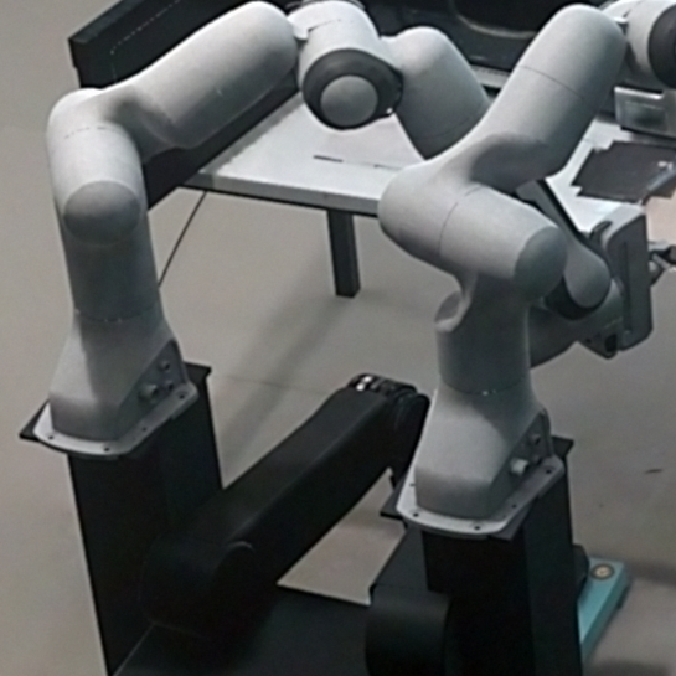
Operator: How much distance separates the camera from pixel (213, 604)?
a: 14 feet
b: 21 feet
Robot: a
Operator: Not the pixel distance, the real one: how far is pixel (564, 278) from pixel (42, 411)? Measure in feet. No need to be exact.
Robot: 2 feet
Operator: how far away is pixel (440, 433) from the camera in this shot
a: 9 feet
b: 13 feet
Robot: b
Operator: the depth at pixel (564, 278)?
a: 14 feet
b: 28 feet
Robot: a
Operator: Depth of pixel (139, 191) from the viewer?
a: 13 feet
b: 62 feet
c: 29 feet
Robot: a
